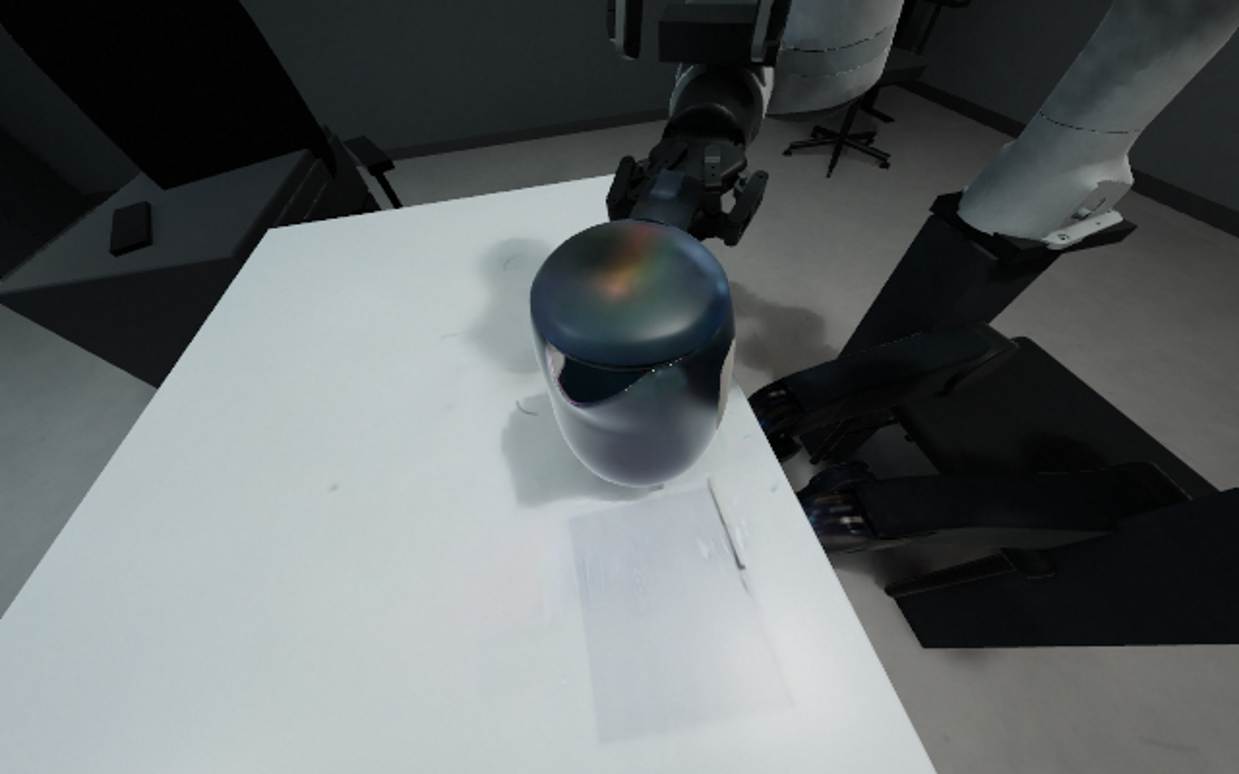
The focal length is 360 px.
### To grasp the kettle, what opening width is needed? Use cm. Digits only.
11.6

